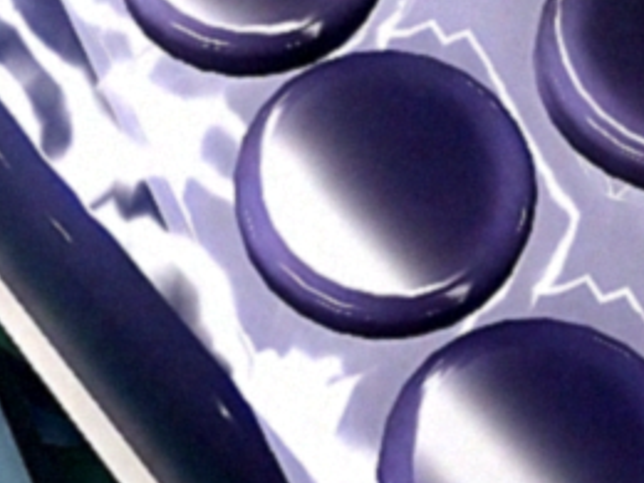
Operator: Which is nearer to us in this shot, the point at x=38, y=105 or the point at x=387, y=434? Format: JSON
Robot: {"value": "point at x=387, y=434"}
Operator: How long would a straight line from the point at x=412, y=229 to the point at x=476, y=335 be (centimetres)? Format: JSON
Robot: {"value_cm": 1.9}
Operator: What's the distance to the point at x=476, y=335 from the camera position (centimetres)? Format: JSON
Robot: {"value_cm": 20.0}
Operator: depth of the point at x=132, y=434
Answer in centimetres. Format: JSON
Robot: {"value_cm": 22.7}
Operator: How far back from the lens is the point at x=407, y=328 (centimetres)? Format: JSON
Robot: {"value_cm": 20.3}
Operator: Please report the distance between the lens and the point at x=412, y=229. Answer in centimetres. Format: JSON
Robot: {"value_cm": 20.5}
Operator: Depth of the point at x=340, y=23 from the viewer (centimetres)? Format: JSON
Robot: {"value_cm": 22.0}
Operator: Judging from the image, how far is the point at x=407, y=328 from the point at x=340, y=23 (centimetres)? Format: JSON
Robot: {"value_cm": 5.2}
